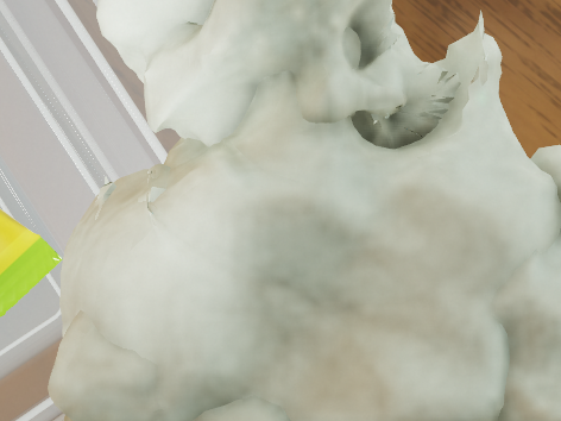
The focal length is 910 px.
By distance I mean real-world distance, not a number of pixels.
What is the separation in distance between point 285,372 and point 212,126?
22mm

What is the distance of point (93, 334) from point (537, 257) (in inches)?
1.40

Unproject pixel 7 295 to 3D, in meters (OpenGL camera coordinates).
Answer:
(-0.070, -0.022, -0.231)

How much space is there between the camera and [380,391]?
6.8cm

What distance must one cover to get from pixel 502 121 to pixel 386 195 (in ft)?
0.05

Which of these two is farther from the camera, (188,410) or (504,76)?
(504,76)

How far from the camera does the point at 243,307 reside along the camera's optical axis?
7.1 centimetres

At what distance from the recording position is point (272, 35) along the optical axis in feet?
0.23

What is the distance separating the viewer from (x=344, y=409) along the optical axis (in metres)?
0.07

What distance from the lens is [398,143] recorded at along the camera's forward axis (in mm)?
81

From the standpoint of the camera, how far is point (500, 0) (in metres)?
0.30

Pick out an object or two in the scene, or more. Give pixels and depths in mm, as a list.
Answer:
- white crumpled paper waste (342, 255): 72 mm

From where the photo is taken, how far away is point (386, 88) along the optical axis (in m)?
0.08

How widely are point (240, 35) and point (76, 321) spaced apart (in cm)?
2.7

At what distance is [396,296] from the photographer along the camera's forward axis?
0.07 meters

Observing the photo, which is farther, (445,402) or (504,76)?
(504,76)

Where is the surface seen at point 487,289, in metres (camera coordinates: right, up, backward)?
(0.016, -0.006, -0.071)
